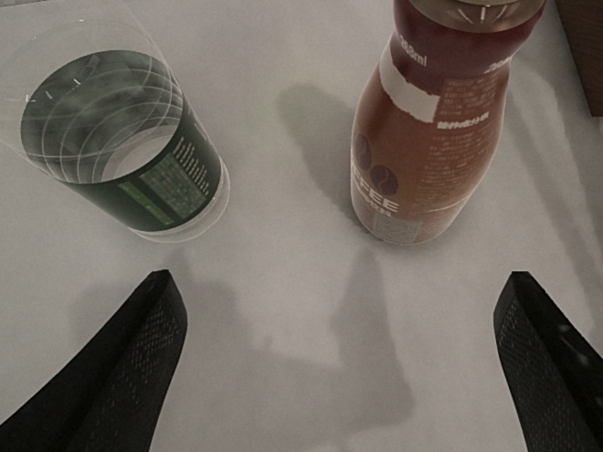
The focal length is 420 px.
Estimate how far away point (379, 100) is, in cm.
13.7
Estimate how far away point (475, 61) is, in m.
0.105
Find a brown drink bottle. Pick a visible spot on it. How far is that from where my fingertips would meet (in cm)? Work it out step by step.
Where the fingertips would meet: pixel (340, 292), depth ≈ 11.8 cm
Brown drink bottle: pixel (440, 26), depth ≈ 9.8 cm
Ahead = object depth - fingertip depth = 9.8 - 11.8 = -2.0 cm
Right of the fingertips ≈ 2.4 cm
Down from the fingertips ≈ -6.6 cm
Total distance = sqrt(ahead^2 + right^2 + down^2) = sqrt((-2.0)^2 + 2.4^2 + (-6.6)^2) = 7.3 cm
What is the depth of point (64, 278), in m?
0.218
